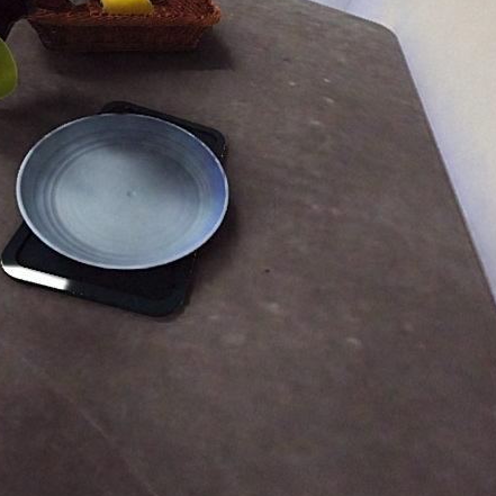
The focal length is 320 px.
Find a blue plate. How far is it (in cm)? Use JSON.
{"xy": [135, 178], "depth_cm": 34.6}
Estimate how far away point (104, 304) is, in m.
0.278
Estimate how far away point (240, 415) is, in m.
0.256
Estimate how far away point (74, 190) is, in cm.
32.2
